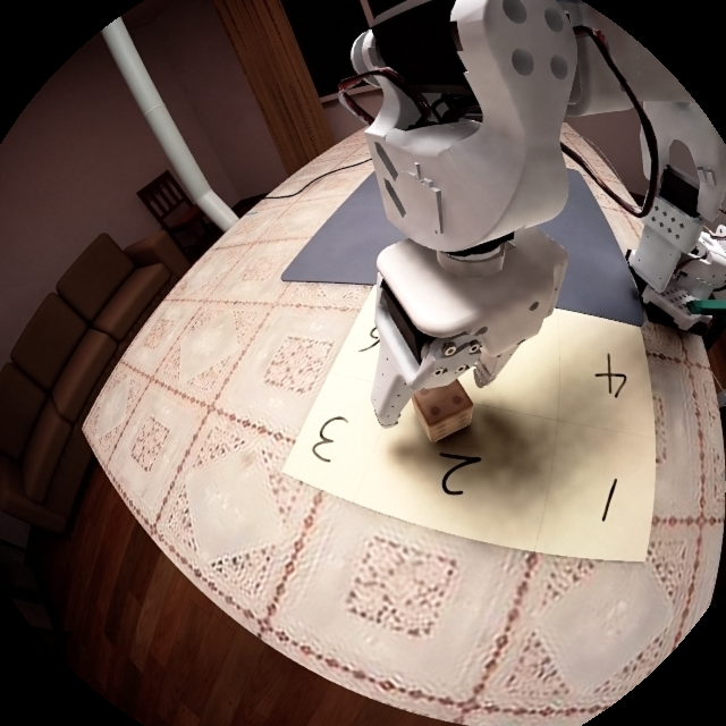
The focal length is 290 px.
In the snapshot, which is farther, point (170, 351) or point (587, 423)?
point (170, 351)

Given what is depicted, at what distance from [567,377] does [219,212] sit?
27.30 inches

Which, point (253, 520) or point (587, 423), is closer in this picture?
point (587, 423)

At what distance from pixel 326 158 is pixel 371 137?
776mm

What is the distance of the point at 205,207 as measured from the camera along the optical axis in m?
0.531

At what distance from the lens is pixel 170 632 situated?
2.136 feet

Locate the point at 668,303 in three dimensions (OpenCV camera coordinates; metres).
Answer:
(0.273, -0.053, 0.153)

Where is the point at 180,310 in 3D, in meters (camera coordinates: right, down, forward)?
(-0.278, -0.080, 0.381)

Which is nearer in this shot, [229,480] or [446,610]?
[446,610]

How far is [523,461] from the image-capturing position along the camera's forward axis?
0.154m

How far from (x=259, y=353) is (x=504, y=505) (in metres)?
0.244

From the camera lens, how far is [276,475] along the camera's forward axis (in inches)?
7.70

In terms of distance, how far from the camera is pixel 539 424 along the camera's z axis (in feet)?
0.536

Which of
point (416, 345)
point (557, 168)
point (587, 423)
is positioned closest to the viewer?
point (557, 168)

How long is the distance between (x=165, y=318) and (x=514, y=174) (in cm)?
48.8

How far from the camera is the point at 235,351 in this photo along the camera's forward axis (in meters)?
0.286

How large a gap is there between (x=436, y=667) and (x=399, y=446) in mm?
148

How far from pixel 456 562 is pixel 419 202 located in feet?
0.573

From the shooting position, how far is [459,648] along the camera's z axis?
0.102 metres

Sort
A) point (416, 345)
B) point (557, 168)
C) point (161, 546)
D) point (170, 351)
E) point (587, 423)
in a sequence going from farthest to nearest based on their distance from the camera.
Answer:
point (170, 351) > point (161, 546) > point (587, 423) > point (416, 345) > point (557, 168)

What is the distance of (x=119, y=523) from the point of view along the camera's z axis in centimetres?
100.7

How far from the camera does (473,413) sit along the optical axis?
182mm

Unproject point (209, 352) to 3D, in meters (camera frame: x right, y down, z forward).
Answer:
(-0.174, -0.012, 0.299)
